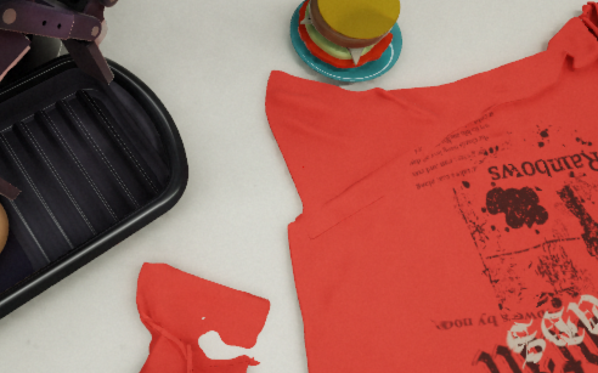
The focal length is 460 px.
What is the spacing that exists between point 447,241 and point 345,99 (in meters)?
0.14

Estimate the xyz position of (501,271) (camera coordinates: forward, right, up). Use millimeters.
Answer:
(353, 151, -64)

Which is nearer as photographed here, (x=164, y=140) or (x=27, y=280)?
(x=27, y=280)

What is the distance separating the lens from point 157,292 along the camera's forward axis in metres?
0.31

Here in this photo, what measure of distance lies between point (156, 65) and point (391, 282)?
0.852 ft

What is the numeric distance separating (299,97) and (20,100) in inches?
8.36

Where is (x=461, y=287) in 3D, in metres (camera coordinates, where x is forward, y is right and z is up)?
(0.344, 0.119, -0.074)

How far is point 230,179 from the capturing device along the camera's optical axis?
1.165ft

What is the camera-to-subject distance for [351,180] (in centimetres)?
36.3

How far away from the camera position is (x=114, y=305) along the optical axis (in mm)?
309

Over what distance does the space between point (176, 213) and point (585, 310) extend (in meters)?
0.31

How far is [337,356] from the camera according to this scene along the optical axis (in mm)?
312

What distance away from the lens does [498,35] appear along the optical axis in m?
0.45

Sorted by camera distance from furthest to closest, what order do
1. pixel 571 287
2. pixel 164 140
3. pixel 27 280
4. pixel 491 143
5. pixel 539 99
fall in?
1. pixel 539 99
2. pixel 491 143
3. pixel 571 287
4. pixel 164 140
5. pixel 27 280

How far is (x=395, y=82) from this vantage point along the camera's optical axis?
16.19 inches

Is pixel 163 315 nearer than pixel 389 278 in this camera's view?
Yes

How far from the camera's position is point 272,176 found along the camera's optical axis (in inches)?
14.21
